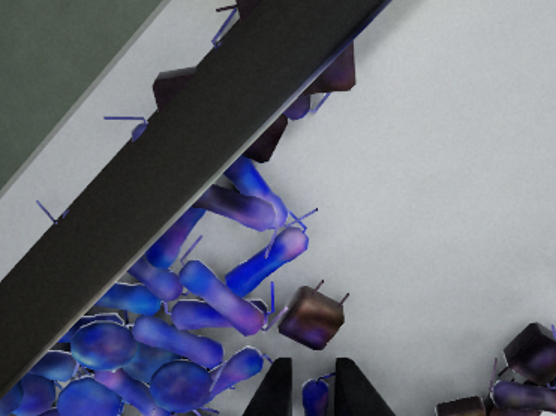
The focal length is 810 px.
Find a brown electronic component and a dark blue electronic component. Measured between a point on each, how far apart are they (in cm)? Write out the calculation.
Brown electronic component: at (309, 316), depth ≈ 14.7 cm
Dark blue electronic component: at (312, 403), depth ≈ 15.6 cm
Offset in the image plane ≈ 1.8 cm
Depth offset = 15.6 - 14.7 = 0.9 cm
Distance = √(offset in the image plane² + depth offset²) = √(1.8² + 0.9²) = 2.0 cm
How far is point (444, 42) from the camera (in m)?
0.13
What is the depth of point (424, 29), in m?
0.13
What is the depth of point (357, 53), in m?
0.13
